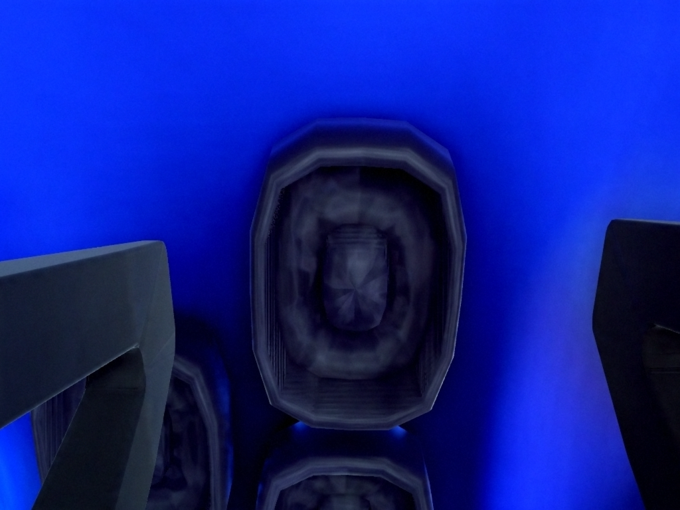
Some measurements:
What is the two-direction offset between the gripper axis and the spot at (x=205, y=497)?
To center the spot at (x=205, y=497) on the tool axis, the gripper moves 3.0cm to the left and 6.0cm down.
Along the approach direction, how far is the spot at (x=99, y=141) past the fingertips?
Around 3.3cm forward.
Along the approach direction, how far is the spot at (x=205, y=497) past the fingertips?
Around 2.9cm forward.
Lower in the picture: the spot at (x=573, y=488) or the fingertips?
The spot at (x=573, y=488) is lower in the picture.
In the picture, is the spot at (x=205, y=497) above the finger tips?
No.
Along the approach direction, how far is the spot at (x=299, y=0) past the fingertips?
Around 3.3cm forward.
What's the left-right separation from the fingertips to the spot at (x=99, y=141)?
I'd say 4.2cm to the left.
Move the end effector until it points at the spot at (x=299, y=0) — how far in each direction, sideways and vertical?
1.1cm to the left and 2.8cm up to line up with the spot at (x=299, y=0).
